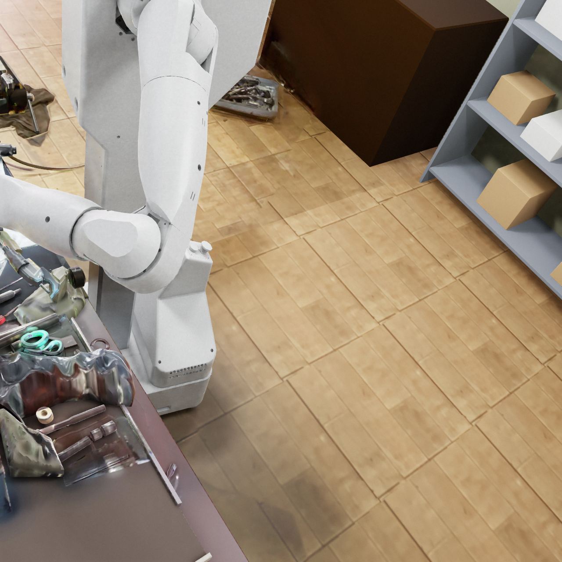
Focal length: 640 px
In this image, the depth of the crumpled grey-green cloth near (21, 455) is roughly 3.5 feet.
The camera sees the long grey metallic cylinder near (50, 318) at a depth of 4.3 feet.
The teal scissors near (33, 346) is at a depth of 4.1 feet.
Of the two, the point at (91, 105) and the point at (173, 372), the one nearest the camera is the point at (91, 105).
Going straight from the long grey metallic cylinder near (50, 318) to the teal scissors near (33, 346) covers 0.2 feet.
Looking through the camera, the point at (410, 463) is about 8.2 feet away.
The distance from the camera to the point at (199, 67) is 3.5 feet.
